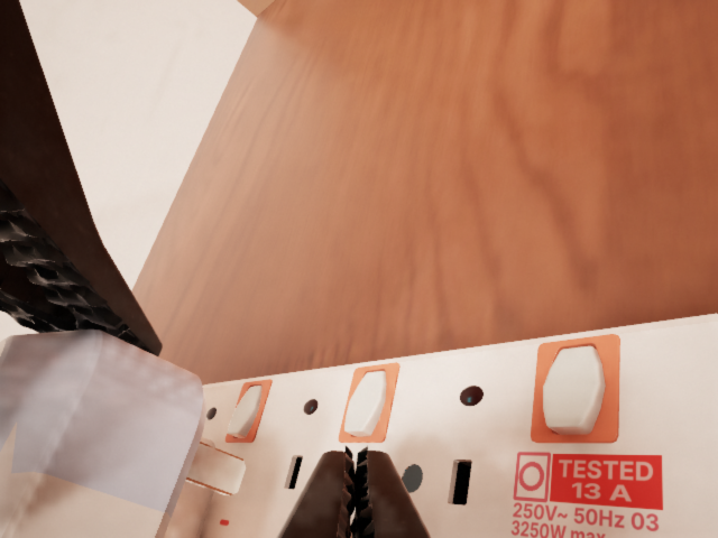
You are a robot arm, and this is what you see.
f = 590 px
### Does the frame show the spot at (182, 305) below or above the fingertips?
Above

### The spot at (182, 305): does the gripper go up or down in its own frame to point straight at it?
Down

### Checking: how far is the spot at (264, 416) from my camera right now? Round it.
18 centimetres

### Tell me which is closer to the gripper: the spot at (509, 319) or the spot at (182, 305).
The spot at (509, 319)

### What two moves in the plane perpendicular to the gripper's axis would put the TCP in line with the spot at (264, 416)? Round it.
Left: 3 centimetres and down: 4 centimetres

